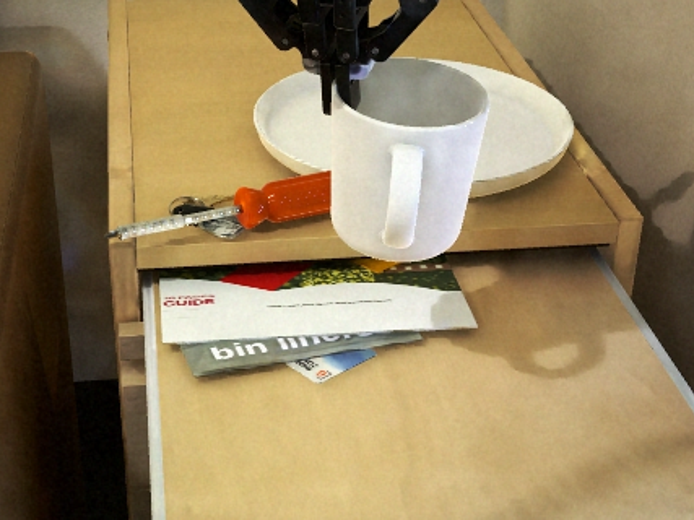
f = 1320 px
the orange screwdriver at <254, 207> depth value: 934 mm
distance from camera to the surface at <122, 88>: 1171 mm
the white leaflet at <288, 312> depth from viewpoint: 906 mm
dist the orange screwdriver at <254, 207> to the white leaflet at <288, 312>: 83 mm
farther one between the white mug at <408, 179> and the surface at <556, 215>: the surface at <556, 215>
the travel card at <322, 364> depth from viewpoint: 861 mm
